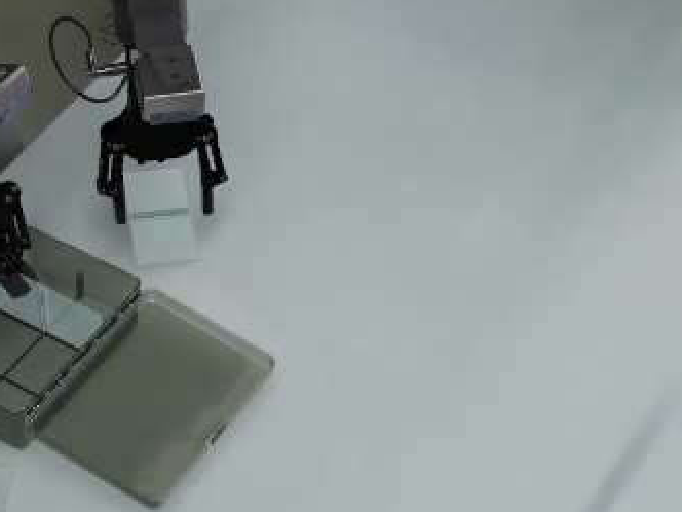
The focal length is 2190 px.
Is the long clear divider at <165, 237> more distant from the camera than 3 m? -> nope
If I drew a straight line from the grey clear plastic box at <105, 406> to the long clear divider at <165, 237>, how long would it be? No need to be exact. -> 0.2 m
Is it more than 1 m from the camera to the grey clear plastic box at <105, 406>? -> yep
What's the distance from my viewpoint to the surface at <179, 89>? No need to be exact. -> 1.5 m
